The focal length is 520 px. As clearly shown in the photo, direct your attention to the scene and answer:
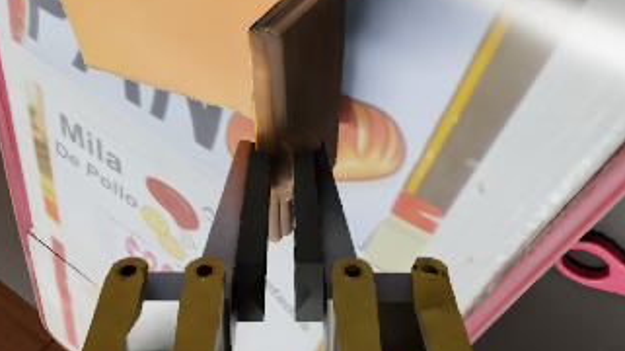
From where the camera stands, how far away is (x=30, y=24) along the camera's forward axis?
371 millimetres

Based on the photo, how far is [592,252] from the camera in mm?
270

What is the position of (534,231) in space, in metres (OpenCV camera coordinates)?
(0.109, 0.024, 0.272)

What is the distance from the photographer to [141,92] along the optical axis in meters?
0.352

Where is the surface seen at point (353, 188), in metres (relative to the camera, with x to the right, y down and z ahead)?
(0.023, 0.004, 0.312)

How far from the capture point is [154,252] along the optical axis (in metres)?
0.493

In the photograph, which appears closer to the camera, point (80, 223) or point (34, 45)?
point (34, 45)

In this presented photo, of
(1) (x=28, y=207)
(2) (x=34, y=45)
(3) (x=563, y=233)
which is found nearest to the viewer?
(3) (x=563, y=233)

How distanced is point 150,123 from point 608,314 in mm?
299

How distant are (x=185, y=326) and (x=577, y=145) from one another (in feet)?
0.616

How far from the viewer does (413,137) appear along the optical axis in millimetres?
269

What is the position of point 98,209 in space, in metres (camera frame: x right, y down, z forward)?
(-0.207, 0.028, 0.502)

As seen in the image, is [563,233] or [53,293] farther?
[53,293]

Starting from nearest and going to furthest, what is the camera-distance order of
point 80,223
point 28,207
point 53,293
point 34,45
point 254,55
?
point 254,55 → point 34,45 → point 80,223 → point 28,207 → point 53,293

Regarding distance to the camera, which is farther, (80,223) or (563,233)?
(80,223)

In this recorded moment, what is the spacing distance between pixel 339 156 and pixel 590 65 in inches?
5.44

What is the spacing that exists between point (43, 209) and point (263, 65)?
1.643 feet

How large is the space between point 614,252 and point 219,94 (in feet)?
0.703

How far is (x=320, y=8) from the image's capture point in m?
0.181

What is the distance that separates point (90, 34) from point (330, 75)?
17.1 centimetres

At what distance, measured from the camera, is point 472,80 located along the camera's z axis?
0.234m

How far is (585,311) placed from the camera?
0.307 metres

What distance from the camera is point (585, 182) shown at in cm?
24.1
